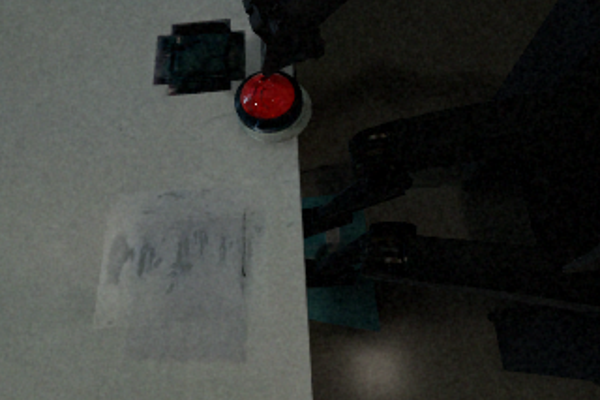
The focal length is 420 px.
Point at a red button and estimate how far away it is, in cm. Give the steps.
Pixel: (263, 111)
Edge pixels: (234, 107), (310, 107)
Span in the image = 310 − 234 = 76 px
Actual span ≈ 11.4 cm
Distance = focal length × actual span / span in the image = 420 × 11.4 / 76 = 63.0 cm
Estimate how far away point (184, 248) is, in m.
0.571
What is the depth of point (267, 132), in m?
0.618
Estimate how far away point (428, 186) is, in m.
1.354
